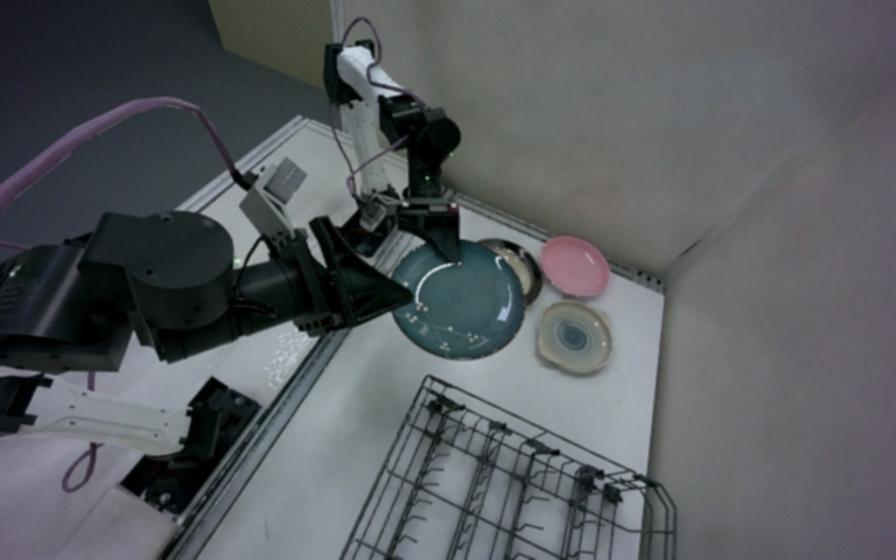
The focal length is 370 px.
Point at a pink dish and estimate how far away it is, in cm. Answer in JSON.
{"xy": [580, 263], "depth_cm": 105.5}
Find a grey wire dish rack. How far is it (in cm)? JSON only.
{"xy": [613, 491], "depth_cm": 71.3}
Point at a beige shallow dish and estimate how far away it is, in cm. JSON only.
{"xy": [580, 326], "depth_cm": 93.1}
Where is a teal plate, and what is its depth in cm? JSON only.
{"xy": [460, 316], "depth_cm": 56.8}
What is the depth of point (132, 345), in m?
0.744
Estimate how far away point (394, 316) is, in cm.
53.0
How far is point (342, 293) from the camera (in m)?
0.313
